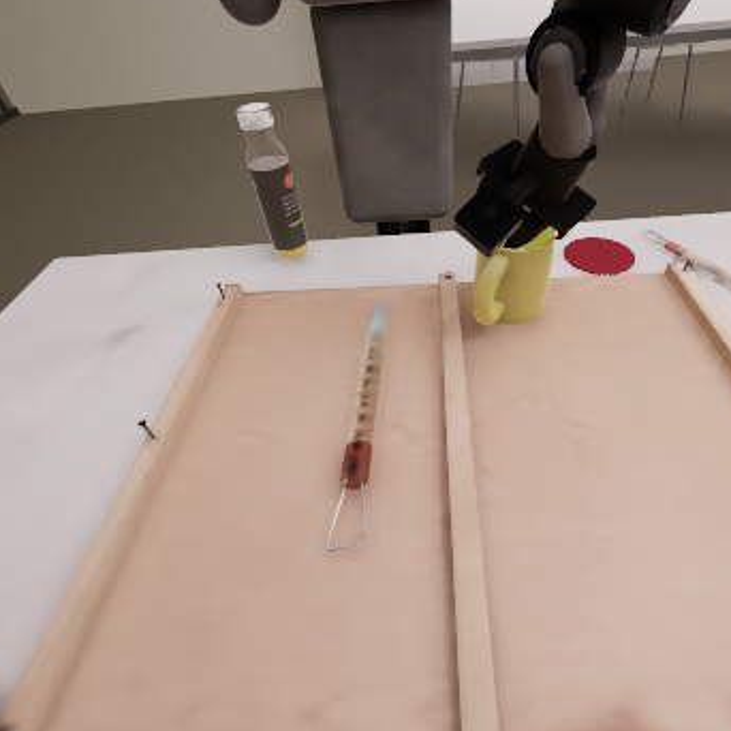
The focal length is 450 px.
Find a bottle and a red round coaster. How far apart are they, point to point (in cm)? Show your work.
Bottle: pixel (261, 163), depth ≈ 53.6 cm
Red round coaster: pixel (603, 255), depth ≈ 58.8 cm
Offset in the image plane ≈ 44.2 cm
Depth offset = 58.8 − 53.6 = 5.2 cm
Distance = √(offset in the image plane² + depth offset²) = √(44.2² + 5.2²) = 44.5 cm
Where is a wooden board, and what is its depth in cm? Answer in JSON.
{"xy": [520, 633], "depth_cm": 28.6}
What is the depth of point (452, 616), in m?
0.296
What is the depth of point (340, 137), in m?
0.617
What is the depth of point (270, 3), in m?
0.536
